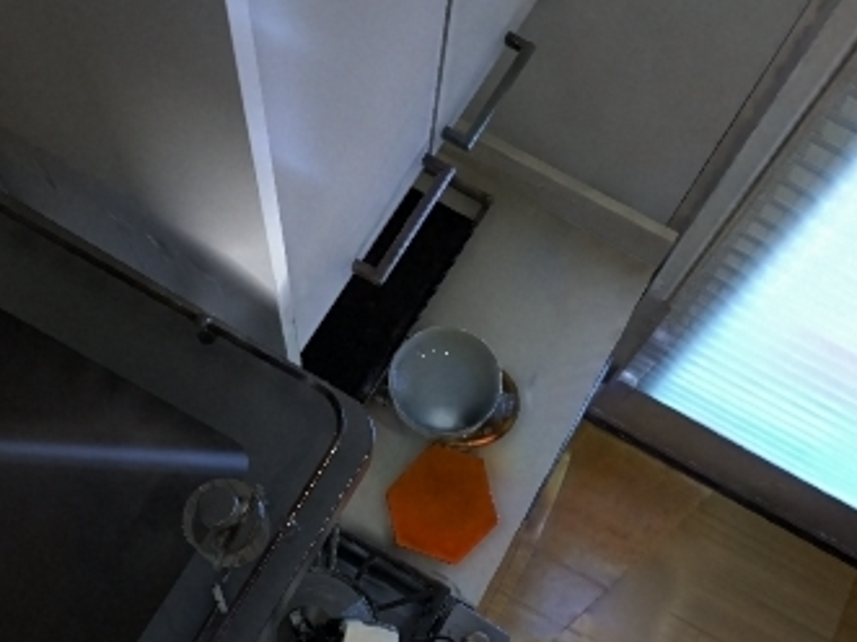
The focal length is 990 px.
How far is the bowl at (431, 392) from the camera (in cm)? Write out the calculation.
True span ≈ 17.9 cm
Opposite edges: (389, 381), (502, 381)
Span in the image = 502 − 389 = 113 px
Depth = focal length × true span / span in the image = 990 × 17.9 / 113 = 156.8 cm
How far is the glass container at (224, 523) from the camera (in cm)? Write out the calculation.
True span ≈ 5.9 cm
Opposite edges: (196, 548), (263, 490)
Span in the image = √((263 − 196)² + (548 − 490)²) = 89 px
Depth = focal length × true span / span in the image = 990 × 5.9 / 89 = 65.6 cm
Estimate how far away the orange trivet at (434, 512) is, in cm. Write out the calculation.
True span ≈ 18.2 cm
Opposite edges: (401, 546), (483, 463)
Span in the image = √((483 − 401)² + (546 − 463)²) = 117 px
Depth = focal length × true span / span in the image = 990 × 18.2 / 117 = 154.0 cm
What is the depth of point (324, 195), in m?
0.879
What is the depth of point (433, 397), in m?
1.584
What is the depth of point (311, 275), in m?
0.976
